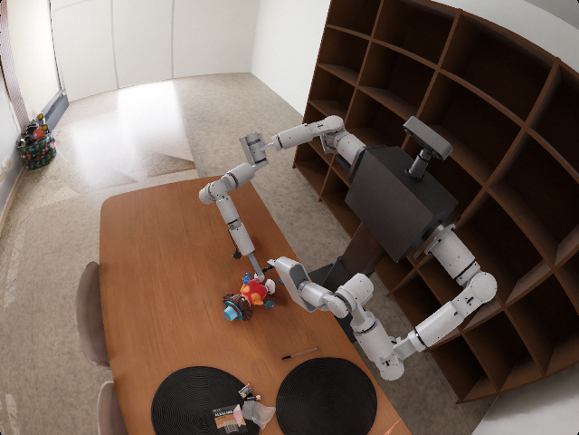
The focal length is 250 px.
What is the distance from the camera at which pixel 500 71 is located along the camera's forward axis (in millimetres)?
943

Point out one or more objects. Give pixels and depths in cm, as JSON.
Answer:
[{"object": "battery blister pack", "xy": [226, 424], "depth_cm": 61.3}, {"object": "black round placemat", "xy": [192, 392], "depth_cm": 66.9}, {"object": "clear plastic bag", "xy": [261, 418], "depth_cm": 64.9}]

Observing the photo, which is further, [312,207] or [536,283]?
[312,207]

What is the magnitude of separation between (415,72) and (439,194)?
4.753 feet

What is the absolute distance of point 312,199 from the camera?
2.631 m

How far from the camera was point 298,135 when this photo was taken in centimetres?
92.0

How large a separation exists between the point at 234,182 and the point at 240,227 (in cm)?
19.6

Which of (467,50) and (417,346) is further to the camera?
(467,50)

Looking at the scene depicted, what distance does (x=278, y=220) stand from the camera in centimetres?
235.1

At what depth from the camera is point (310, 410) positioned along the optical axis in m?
0.695

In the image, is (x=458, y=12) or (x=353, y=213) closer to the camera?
(x=458, y=12)

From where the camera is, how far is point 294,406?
2.298ft

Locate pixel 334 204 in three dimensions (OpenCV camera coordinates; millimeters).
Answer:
(457, -134, 2506)

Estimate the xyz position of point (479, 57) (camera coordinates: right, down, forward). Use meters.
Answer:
(1.226, -1.033, 1.034)

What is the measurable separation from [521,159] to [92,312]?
8.018ft

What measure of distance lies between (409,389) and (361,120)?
223.5 cm

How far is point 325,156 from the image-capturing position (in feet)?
7.717

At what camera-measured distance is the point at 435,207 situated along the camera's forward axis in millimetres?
614
